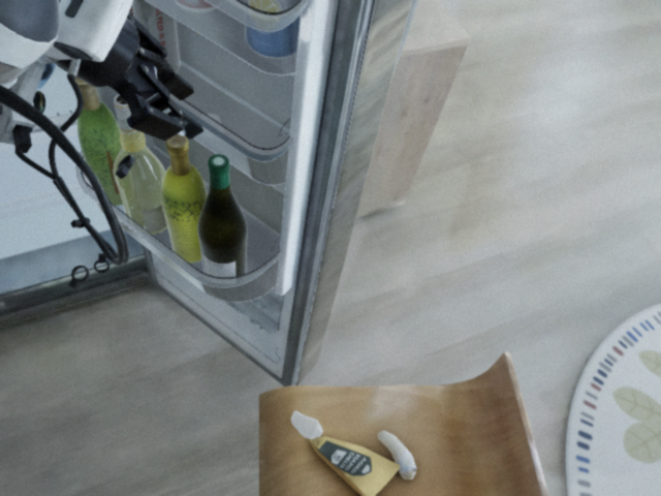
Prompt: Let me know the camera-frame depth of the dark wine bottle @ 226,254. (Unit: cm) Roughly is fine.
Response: 87

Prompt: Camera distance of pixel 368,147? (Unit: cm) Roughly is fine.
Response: 83

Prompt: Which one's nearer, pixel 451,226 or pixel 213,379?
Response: pixel 213,379

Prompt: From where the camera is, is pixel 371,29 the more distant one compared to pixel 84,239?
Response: No.

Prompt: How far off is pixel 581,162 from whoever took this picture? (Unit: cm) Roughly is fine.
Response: 222

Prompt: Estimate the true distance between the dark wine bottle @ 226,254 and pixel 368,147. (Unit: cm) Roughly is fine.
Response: 27

